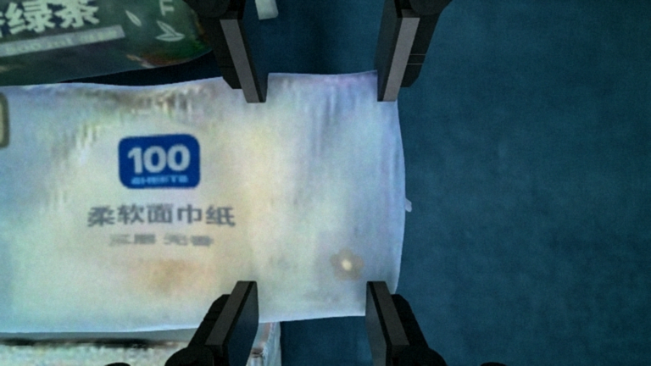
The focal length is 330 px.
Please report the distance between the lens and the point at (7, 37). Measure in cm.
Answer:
16.7
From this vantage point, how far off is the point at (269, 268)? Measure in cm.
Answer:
13.1
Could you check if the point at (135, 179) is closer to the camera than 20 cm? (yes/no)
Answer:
Yes
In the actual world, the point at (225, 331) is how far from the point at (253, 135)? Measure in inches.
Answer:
2.9
